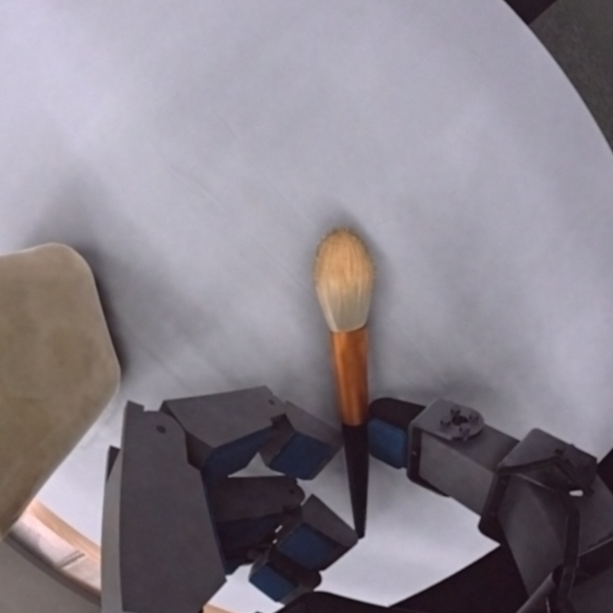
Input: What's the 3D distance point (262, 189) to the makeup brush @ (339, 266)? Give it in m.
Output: 0.050 m
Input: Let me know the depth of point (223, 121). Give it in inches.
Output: 4.9 in
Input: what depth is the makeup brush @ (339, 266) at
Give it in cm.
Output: 11.1 cm
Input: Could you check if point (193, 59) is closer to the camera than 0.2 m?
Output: Yes
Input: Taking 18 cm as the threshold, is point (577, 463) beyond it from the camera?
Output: No
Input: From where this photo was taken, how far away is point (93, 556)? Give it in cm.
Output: 25.6 cm
